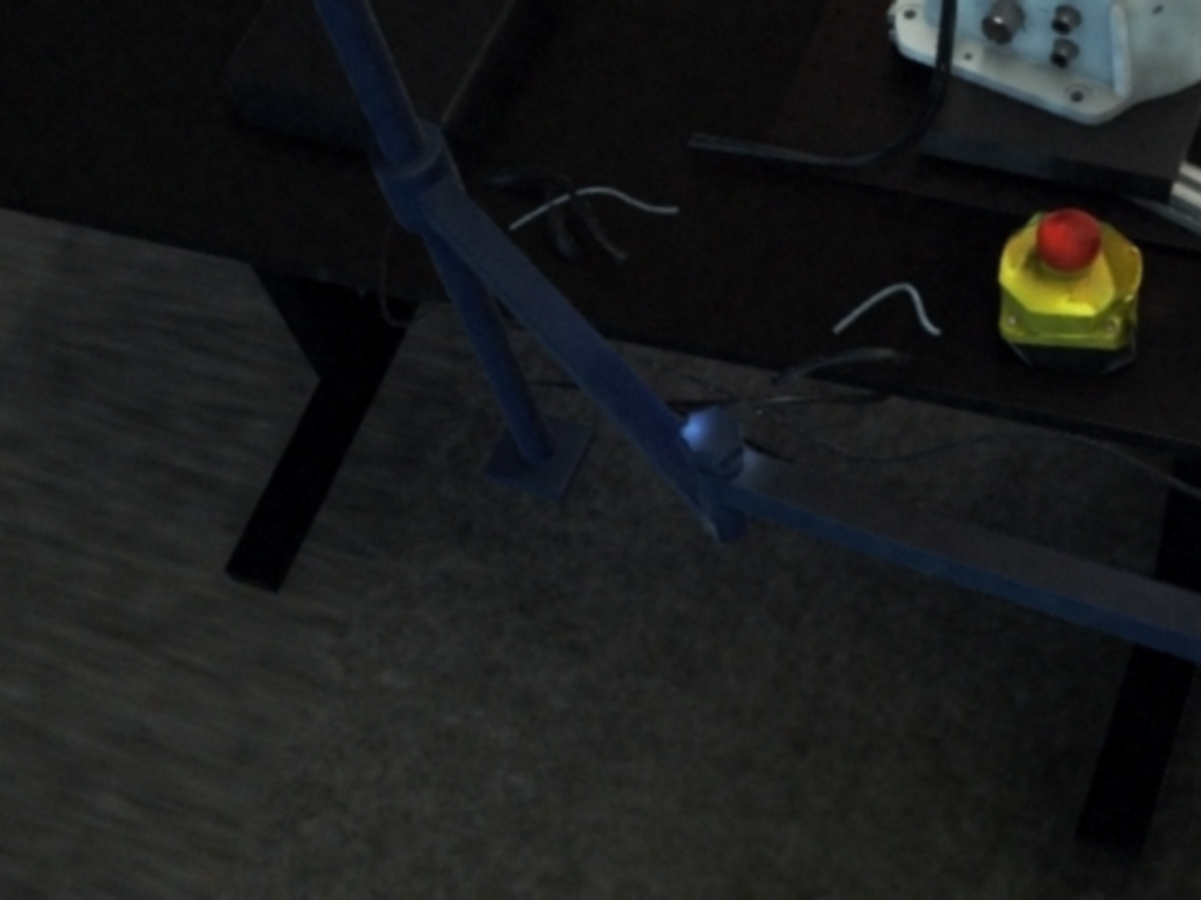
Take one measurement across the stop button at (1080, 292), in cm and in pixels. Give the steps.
Physical size ≈ 8.1 cm
Edge pixels: (1001, 288), (1137, 296)
Apparent size = √((1137 − 1001)² + (296 − 288)²) = 136 px
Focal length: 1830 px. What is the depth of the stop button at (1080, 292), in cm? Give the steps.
Depth = focal length × physical size ÷ apparent size = 1830 × 8.1 ÷ 136 = 109.0 cm
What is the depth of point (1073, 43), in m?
1.161
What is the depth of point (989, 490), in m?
1.977
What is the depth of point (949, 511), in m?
1.976
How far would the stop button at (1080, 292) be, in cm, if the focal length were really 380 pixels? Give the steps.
Depth = focal length × physical size ÷ apparent size = 380 × 8.1 ÷ 136 = 22.6 cm
